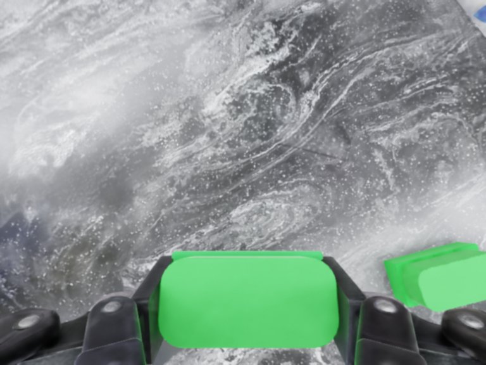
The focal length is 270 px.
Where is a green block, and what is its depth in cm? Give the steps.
Pixel: (225, 282)
Edges: (159, 299), (337, 299)
Size in the image = 337 - 159 = 178 px
Real size ≈ 5.9 cm
Depth = focal length * real size / size in the image = 270 * 5.9 / 178 = 8.9 cm
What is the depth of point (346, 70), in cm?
23.9
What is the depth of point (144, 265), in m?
0.223
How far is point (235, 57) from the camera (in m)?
0.244
